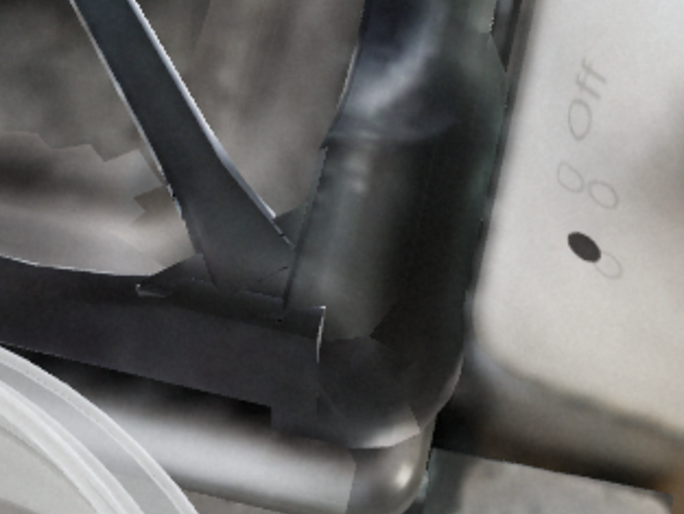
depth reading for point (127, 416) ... 174 mm.
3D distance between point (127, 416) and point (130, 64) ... 50 mm.
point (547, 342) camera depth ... 162 mm.
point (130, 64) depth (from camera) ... 158 mm.
